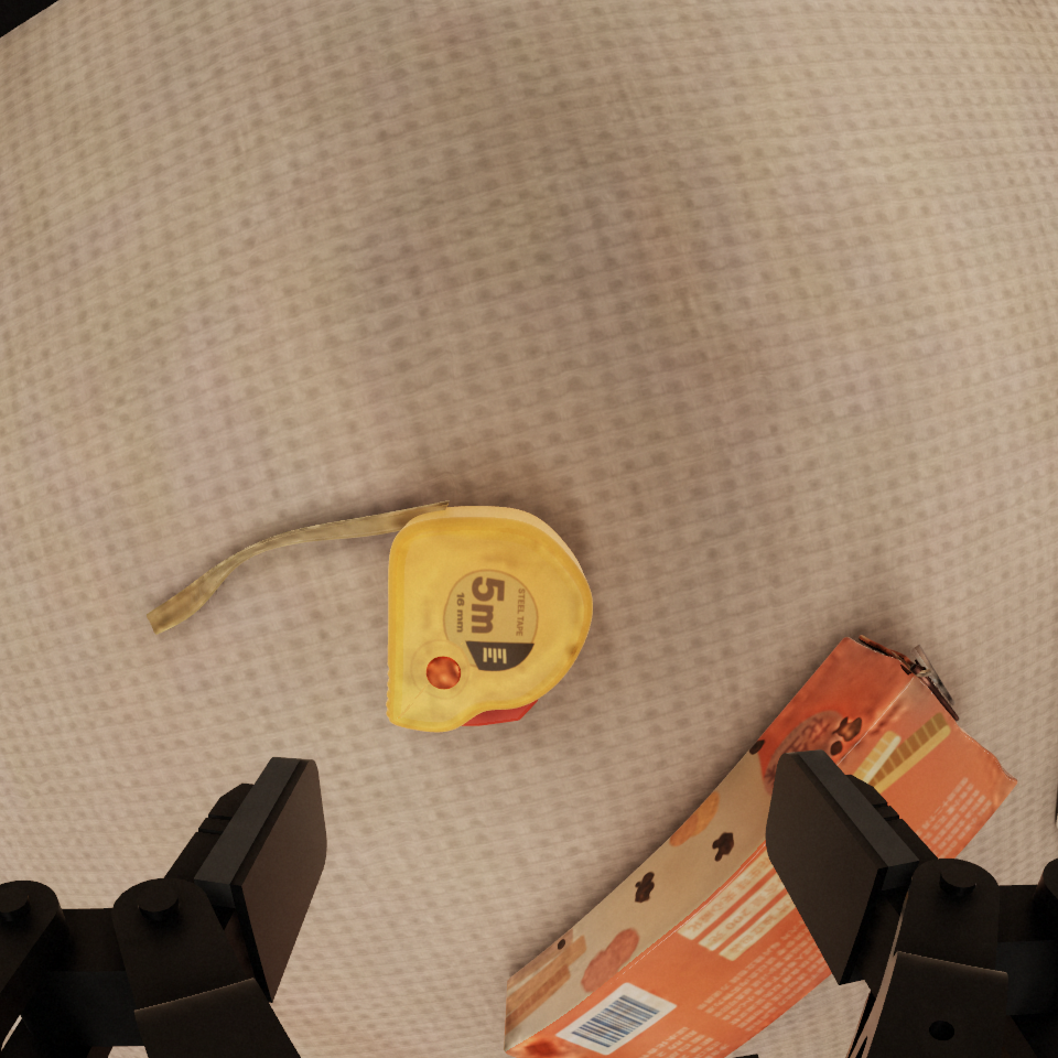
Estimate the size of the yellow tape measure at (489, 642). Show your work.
True span: about 7.4 cm
Endpoints: (488, 725), (491, 507)
Apparent span = sqrt((491 - 488)^2 + (725 - 507)^2) = 218 px
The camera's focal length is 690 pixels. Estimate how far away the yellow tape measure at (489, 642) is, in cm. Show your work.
Depth = focal length * true span / apparent span = 690 * 7.4 / 218 = 23.4 cm
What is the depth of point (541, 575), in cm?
21.2
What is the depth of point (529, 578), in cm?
21.2
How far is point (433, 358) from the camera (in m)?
0.238
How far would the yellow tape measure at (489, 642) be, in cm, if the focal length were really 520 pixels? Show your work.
Depth = focal length * true span / apparent span = 520 * 7.4 / 218 = 17.7 cm
